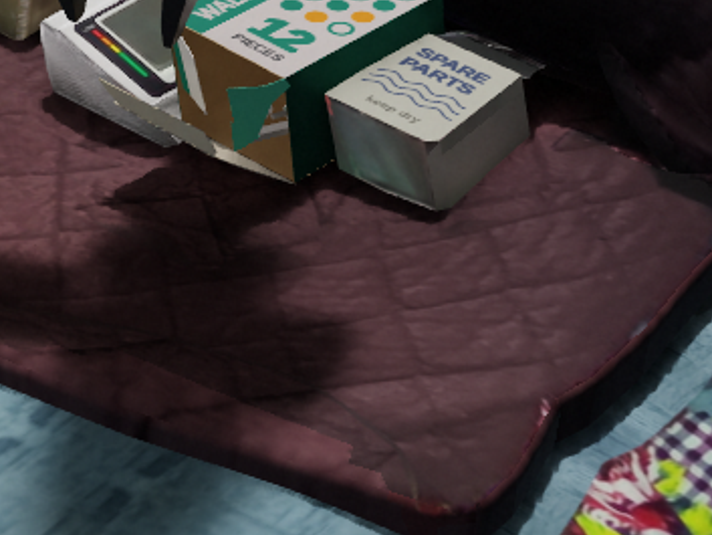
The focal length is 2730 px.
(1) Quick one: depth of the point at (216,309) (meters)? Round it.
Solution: 1.3m
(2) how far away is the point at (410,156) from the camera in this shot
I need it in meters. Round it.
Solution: 1.3m
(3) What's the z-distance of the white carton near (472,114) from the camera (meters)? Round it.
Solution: 1.3m
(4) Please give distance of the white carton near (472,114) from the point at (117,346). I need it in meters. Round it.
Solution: 0.2m
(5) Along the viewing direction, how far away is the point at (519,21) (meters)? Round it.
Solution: 1.4m
